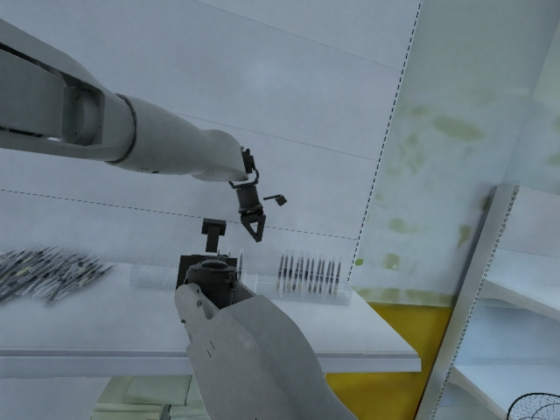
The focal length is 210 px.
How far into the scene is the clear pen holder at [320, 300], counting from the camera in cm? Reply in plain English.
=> Around 66.1 centimetres.
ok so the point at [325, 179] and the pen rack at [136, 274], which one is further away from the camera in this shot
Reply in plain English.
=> The point at [325, 179] is further.
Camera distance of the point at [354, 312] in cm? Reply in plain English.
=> It's about 63.3 centimetres away.
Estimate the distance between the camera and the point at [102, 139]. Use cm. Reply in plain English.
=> About 23.7 centimetres.
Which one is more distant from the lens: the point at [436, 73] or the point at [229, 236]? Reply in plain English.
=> It would be the point at [436, 73].
